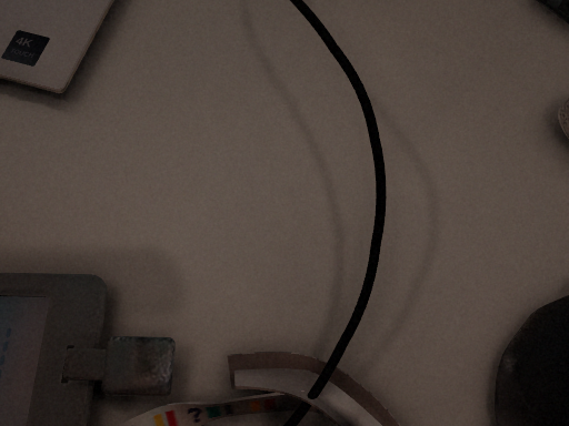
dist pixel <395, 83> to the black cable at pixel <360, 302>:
4.8 inches
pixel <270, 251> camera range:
9.8 inches
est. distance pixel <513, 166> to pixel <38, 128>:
8.2 inches
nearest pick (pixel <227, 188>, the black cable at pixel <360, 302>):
the black cable at pixel <360, 302>
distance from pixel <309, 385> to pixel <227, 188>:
3.6 inches
